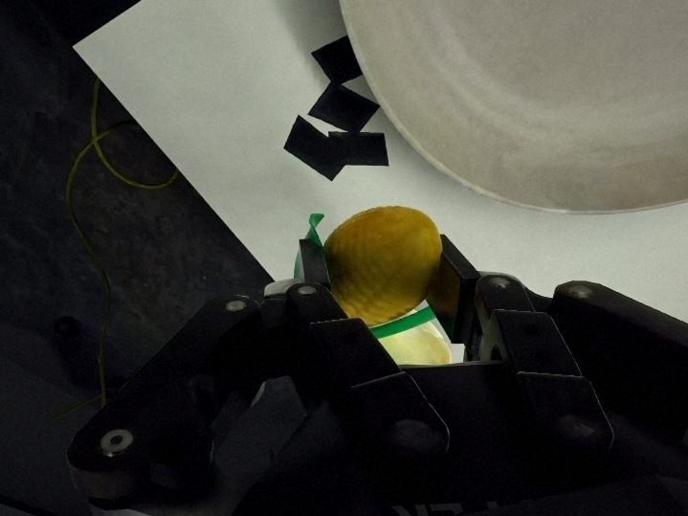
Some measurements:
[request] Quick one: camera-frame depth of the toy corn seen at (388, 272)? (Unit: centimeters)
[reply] 15.1 centimetres
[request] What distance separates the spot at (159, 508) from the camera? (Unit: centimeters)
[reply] 7.5 centimetres
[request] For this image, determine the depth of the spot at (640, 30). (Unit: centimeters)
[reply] 20.9 centimetres
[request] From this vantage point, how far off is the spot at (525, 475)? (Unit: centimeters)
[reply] 7.8 centimetres
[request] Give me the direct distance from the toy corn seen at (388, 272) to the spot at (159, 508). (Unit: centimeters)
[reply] 9.5 centimetres
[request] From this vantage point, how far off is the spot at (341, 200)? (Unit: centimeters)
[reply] 25.5 centimetres
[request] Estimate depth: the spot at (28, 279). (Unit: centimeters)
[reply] 126.7 centimetres
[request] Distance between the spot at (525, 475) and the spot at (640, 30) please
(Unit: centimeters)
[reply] 19.9 centimetres
